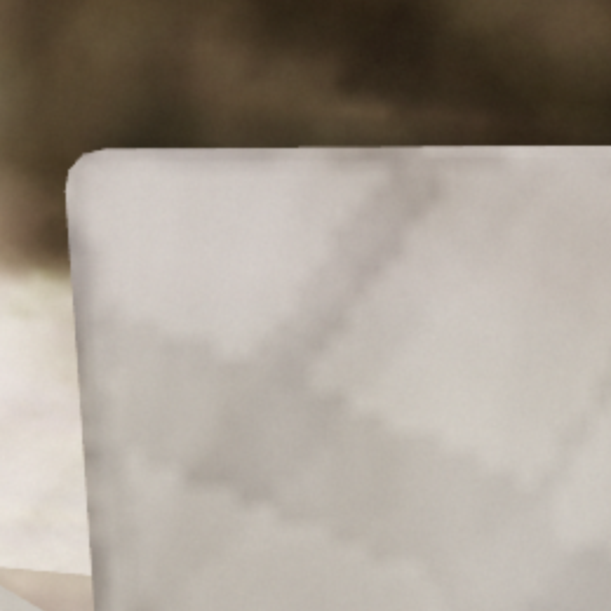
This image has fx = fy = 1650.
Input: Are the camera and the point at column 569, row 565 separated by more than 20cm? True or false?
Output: false
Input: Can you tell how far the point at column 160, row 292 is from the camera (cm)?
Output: That's 11.1cm.
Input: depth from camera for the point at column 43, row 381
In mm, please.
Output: 162mm from the camera.
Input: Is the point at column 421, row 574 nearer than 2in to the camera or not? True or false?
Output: false
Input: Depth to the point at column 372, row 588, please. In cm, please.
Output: Close to 11.5cm.
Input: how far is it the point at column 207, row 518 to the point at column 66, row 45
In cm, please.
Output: approx 5.4cm
